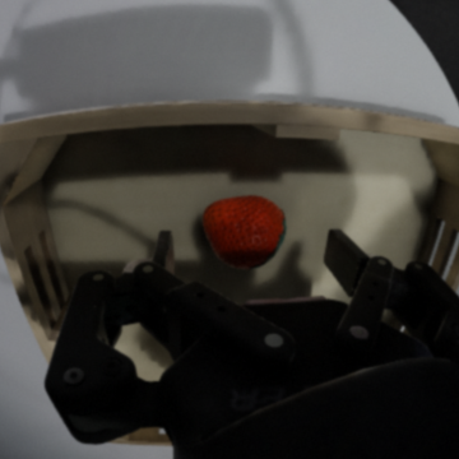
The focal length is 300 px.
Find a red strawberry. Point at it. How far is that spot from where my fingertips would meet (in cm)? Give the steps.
Where the fingertips would meet: at (249, 235), depth ≈ 17.0 cm
Red strawberry: at (226, 226), depth ≈ 15.1 cm
Ahead = object depth − fingertip depth = 15.1 − 17.0 = -1.9 cm
Right of the fingertips ≈ -1.6 cm
Down from the fingertips ≈ -0.5 cm
Distance = √(ahead² + right² + down²) = √((-1.9)² + (-1.6)² + (-0.5)²) = 2.5 cm
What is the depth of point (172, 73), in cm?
15.3
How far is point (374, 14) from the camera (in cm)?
13.1
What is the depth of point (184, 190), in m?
0.177
